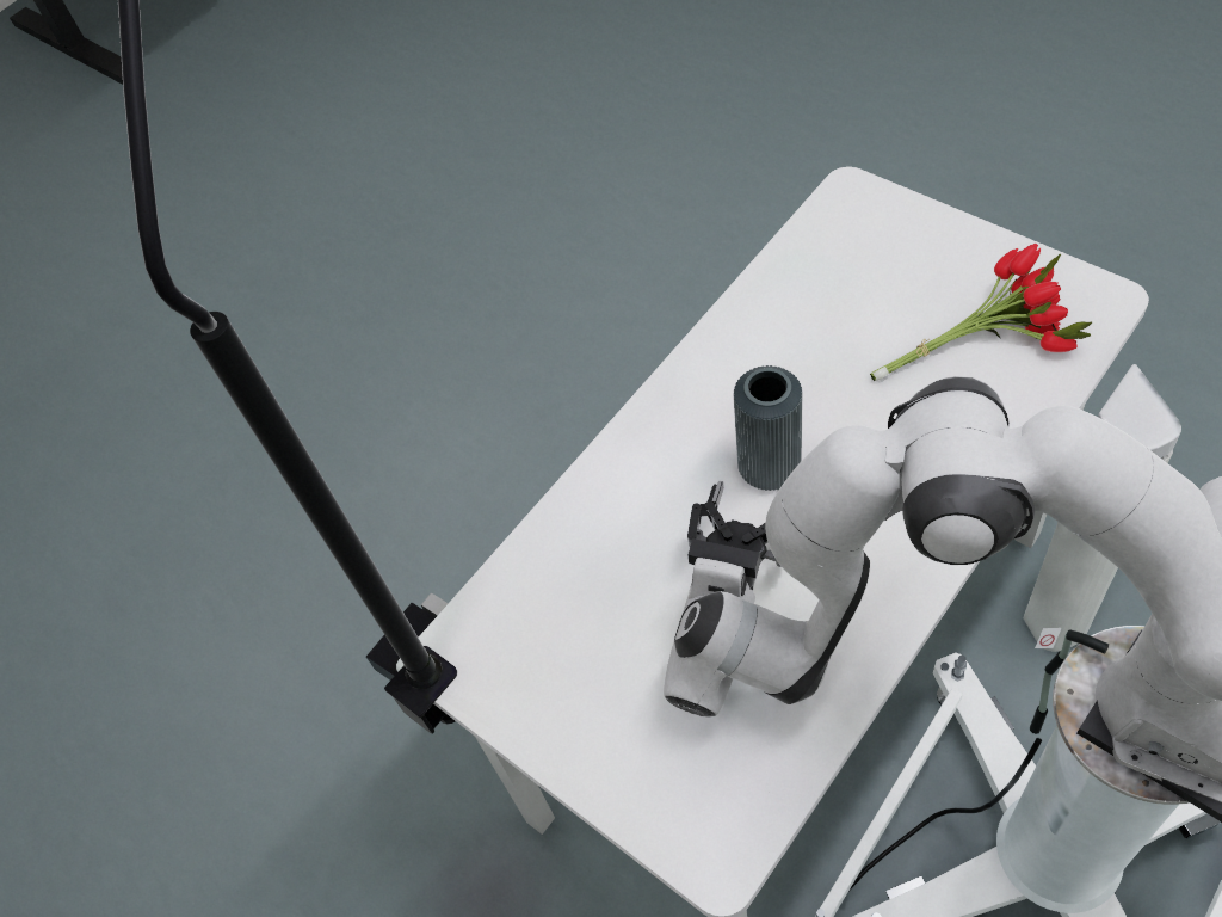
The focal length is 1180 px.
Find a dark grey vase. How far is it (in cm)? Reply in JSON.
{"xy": [781, 393], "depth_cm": 169.9}
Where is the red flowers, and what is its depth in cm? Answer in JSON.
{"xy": [1042, 300], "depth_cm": 177.6}
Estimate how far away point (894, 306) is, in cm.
193.2
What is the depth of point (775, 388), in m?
1.70
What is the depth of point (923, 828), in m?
2.19
